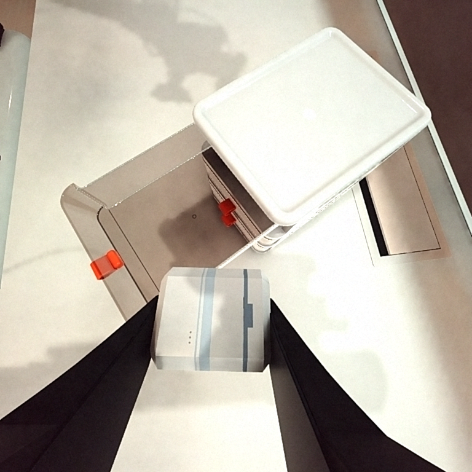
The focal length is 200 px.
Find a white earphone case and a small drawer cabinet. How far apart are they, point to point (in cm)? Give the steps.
White earphone case: at (223, 338), depth: about 8.7 cm
Small drawer cabinet: at (303, 146), depth: about 16.4 cm
Offset in the image plane: about 13.1 cm
Depth offset = 16.4 - 8.7 = 7.7 cm
Total distance = sqrt(offset in the image plane^2 + depth offset^2) = sqrt(13.1^2 + 7.7^2) = 15.2 cm
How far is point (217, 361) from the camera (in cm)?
8.5
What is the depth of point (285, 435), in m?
0.07
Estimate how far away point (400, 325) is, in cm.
27.6
